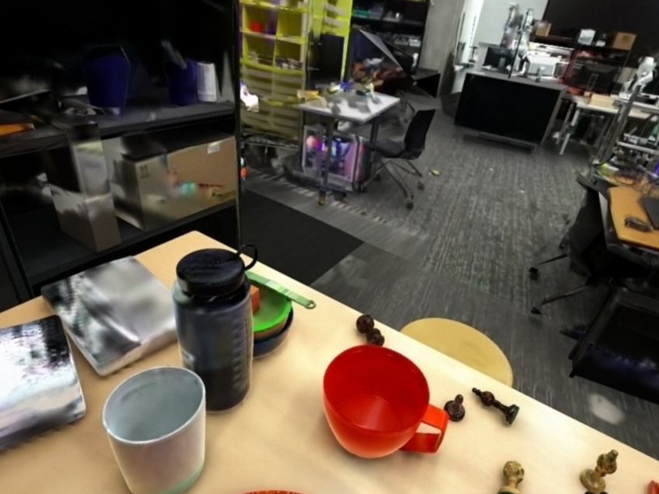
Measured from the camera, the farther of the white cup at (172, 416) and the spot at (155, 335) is the spot at (155, 335).
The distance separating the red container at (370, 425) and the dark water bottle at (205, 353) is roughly 24.3 cm.
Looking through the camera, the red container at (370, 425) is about 53.5 cm away.
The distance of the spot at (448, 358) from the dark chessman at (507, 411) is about 12.9 cm.
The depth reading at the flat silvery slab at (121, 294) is 66.2 cm.
